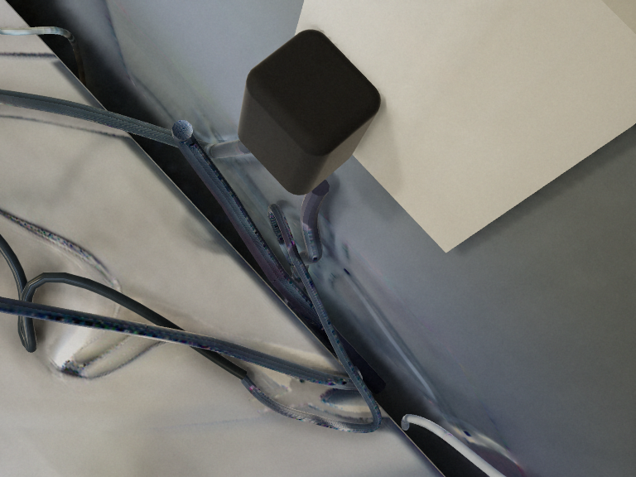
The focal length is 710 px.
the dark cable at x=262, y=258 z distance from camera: 365 millimetres
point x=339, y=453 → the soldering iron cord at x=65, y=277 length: 157 millimetres
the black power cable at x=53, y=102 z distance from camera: 347 millimetres
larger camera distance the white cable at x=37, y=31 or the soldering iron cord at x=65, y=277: The white cable
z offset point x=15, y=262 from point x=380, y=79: 136 millimetres
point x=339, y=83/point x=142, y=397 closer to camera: Point x=339, y=83
